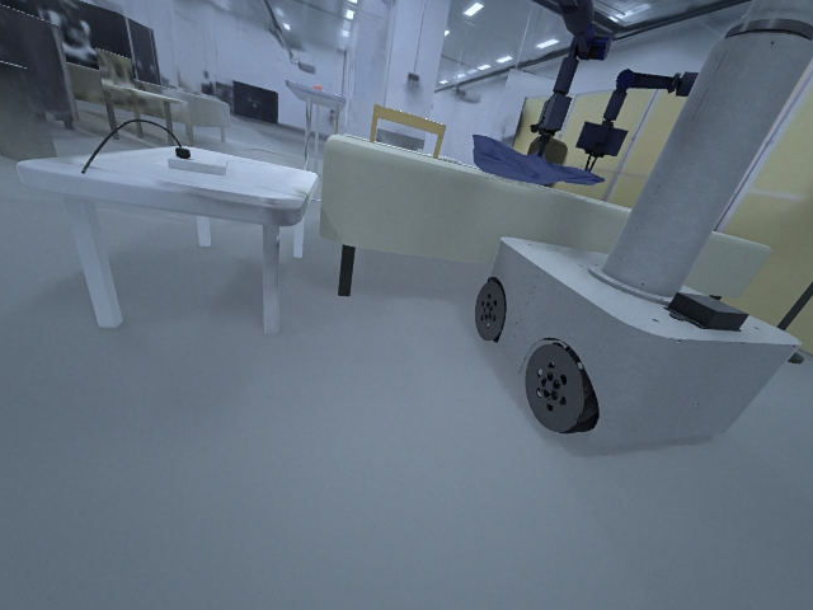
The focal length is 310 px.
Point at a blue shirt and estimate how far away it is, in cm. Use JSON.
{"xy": [490, 163], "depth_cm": 113.2}
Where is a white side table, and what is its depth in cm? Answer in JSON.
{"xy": [288, 196], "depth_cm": 74.0}
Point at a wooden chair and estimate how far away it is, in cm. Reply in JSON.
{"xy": [441, 127], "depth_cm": 200.8}
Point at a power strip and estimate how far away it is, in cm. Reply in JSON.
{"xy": [211, 164], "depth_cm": 75.3}
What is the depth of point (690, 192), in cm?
64.4
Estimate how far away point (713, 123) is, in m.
0.604
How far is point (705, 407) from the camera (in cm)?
67.6
